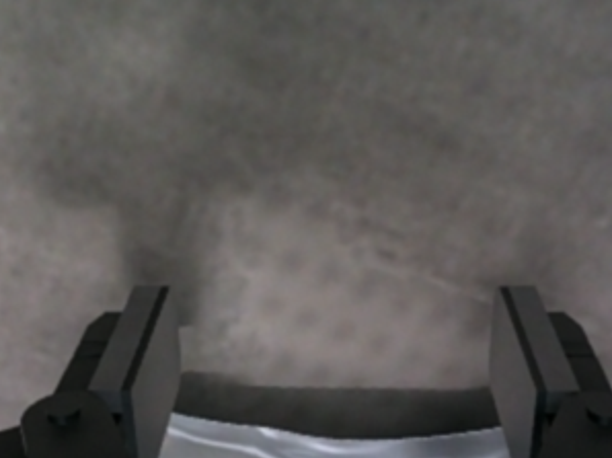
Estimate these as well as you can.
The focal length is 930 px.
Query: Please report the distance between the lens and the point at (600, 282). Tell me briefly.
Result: The camera is separated from the point at (600, 282) by 17.9cm.
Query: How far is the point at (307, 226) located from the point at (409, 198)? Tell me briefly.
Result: The point at (307, 226) and the point at (409, 198) are 2.0cm apart.
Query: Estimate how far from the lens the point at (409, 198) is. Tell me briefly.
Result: From the viewpoint of this photo, the point at (409, 198) is 17.2cm away.
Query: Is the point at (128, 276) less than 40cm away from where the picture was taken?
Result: yes
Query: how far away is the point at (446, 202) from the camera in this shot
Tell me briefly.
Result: The distance from the camera to the point at (446, 202) is 17.2cm.
